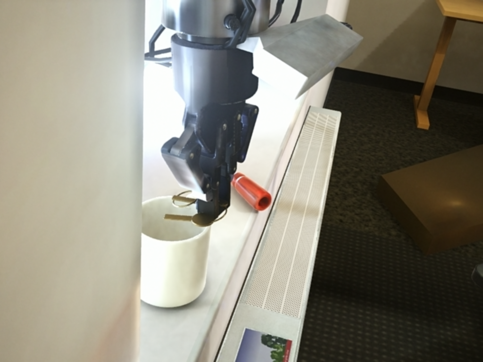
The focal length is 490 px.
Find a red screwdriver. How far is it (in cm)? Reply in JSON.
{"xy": [263, 201], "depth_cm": 76.8}
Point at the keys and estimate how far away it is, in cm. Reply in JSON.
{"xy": [209, 219], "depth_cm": 47.2}
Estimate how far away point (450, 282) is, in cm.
188.7
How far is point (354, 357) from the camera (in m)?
1.525
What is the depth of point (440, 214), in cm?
211.5
